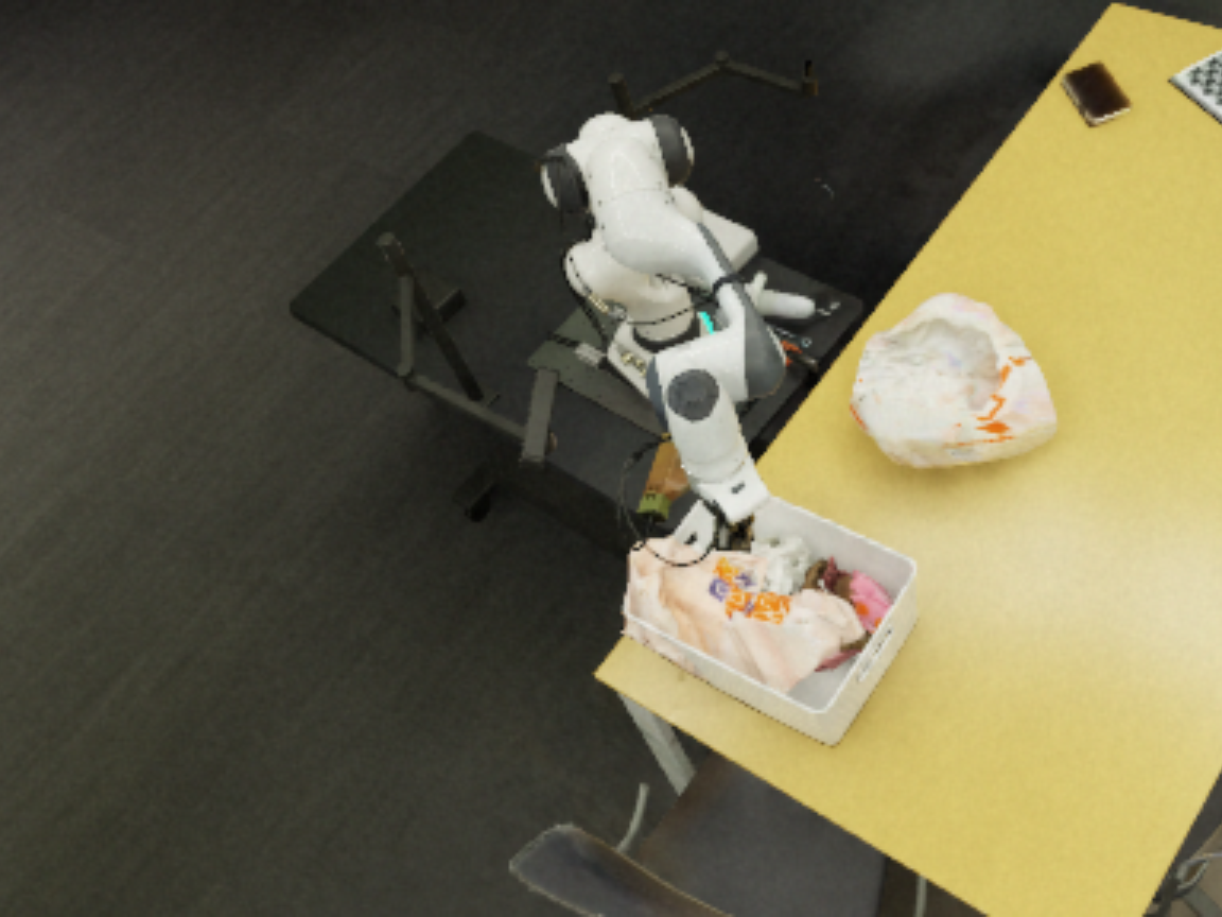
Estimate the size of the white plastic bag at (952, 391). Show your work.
Actual size ≈ 30.3 cm
Opposite edges: (875, 440), (1024, 347)
Size in pixels = √((1024 − 875)² + (440 − 347)²) = 176 px
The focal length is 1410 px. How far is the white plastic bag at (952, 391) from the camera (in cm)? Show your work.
Distance from the camera = focal length × actual size ÷ size in pixels = 1410 × 30.3 ÷ 176 = 242.7 cm
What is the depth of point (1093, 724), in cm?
208.8
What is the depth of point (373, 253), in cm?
304.8
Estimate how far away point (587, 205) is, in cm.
201.9
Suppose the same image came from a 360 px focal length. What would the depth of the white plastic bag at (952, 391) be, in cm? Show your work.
Distance from the camera = focal length × actual size ÷ size in pixels = 360 × 30.3 ÷ 176 = 62.0 cm
